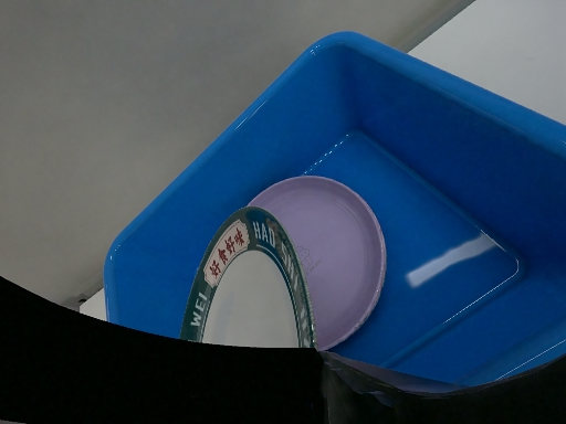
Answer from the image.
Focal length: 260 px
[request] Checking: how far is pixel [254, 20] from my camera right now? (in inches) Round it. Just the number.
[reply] 11
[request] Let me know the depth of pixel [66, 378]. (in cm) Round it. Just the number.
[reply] 2
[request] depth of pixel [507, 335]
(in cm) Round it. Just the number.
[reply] 14
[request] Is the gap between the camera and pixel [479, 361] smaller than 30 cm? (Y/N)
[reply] Y
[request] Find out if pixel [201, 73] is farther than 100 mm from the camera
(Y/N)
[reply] Y
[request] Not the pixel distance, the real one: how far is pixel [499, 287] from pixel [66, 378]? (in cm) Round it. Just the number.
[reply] 30
